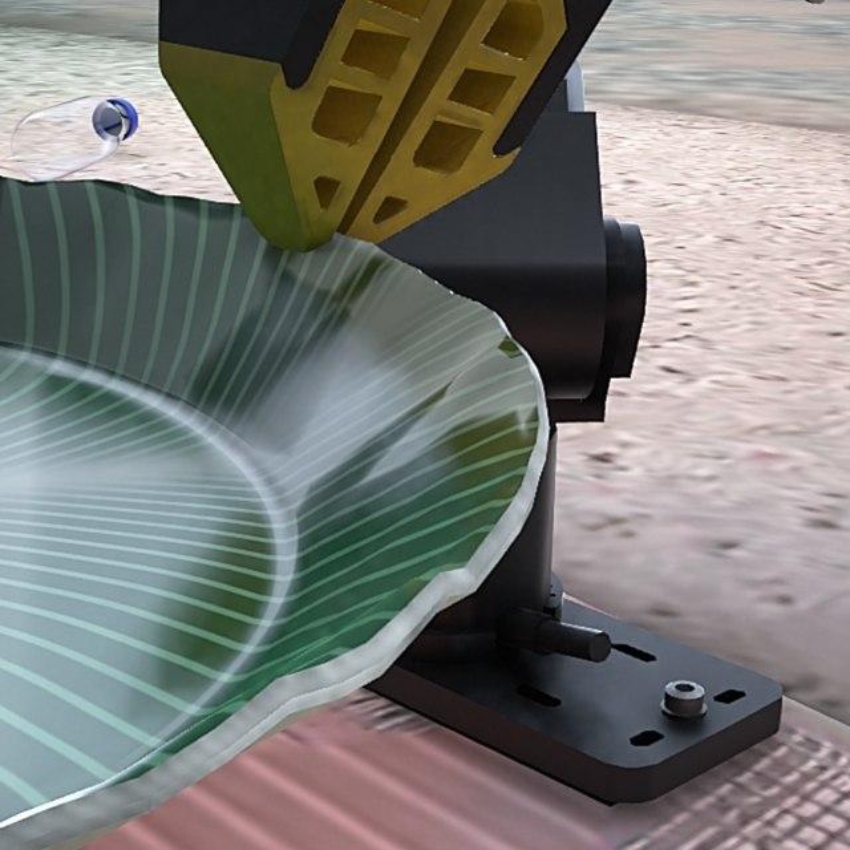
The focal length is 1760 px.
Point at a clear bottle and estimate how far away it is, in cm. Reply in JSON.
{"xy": [41, 154], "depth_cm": 128.1}
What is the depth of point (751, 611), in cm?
56.1
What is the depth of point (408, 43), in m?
0.284
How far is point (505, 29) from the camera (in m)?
0.304
